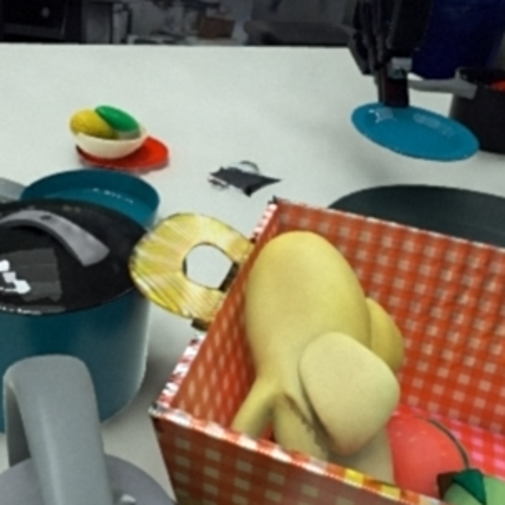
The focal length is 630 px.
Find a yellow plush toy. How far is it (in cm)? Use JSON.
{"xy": [318, 336], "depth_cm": 24.2}
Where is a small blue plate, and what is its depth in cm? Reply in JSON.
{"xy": [398, 131], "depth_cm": 50.9}
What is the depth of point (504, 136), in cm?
72.0
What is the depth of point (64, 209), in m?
0.352
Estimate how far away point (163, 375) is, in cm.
36.2
